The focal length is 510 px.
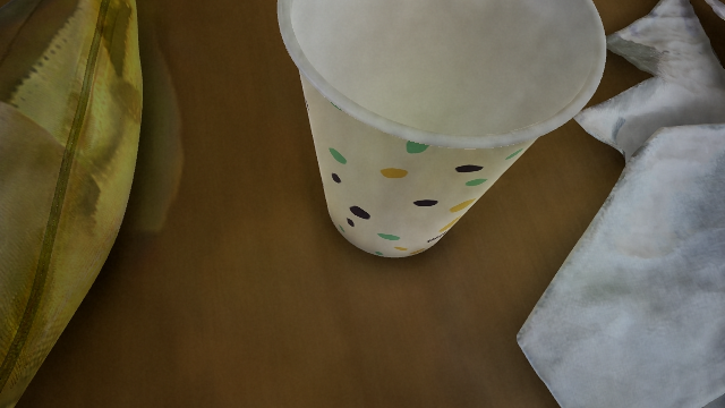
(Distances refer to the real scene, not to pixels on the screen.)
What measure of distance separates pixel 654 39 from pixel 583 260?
17.6 centimetres

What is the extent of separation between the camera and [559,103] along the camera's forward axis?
148 millimetres

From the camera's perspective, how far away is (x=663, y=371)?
0.628 feet

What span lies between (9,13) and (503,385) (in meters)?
0.258

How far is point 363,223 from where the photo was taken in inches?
7.57

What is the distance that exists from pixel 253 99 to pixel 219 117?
2.0 centimetres

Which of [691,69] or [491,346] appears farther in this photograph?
[691,69]

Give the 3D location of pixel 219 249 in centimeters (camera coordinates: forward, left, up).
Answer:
(21.9, 6.2, -2.0)

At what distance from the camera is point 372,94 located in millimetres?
219

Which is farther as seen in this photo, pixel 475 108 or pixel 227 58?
pixel 227 58

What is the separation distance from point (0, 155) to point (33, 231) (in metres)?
0.030

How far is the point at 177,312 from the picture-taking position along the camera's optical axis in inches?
8.06

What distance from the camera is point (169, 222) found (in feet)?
0.732

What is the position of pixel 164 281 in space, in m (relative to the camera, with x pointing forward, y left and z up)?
(0.210, 0.082, -0.032)

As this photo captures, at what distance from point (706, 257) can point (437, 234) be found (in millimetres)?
113

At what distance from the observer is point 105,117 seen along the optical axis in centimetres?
21.3

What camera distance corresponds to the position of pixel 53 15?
0.714 ft

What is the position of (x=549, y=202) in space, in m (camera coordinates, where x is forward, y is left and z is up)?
(0.245, -0.091, 0.001)

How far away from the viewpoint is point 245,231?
0.224 meters

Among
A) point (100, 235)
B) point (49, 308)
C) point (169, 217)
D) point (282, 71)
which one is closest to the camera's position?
point (49, 308)

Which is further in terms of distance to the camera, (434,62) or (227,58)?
(227,58)

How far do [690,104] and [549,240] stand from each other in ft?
0.373

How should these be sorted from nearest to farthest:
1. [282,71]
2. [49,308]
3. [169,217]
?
[49,308]
[169,217]
[282,71]
